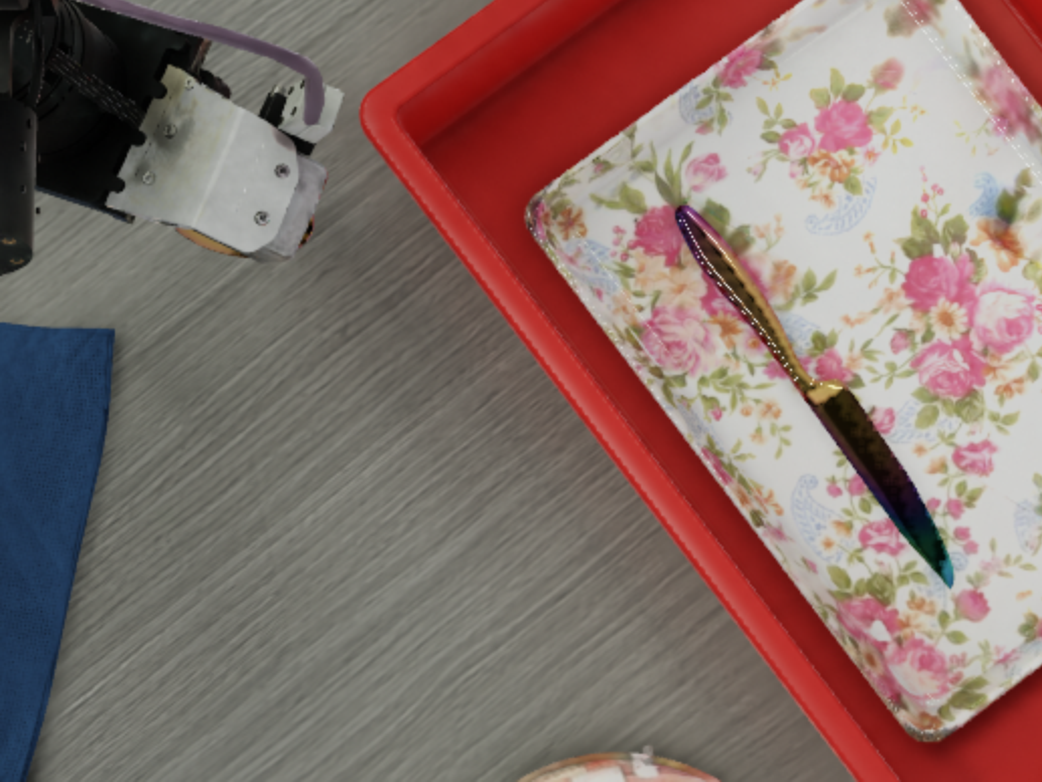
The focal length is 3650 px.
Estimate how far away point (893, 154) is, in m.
1.624
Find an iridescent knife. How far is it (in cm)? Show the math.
Position in the image: (877, 478)
Edges: (682, 205), (953, 564)
Size in the image = √((953 - 682)² + (564 - 205)²) = 450 px
Actual size ≈ 19.7 cm
Depth = focal length · actual size / size in the image = 3650 · 19.7 / 450 = 159.8 cm
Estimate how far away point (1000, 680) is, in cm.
157.4
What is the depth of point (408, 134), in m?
1.578
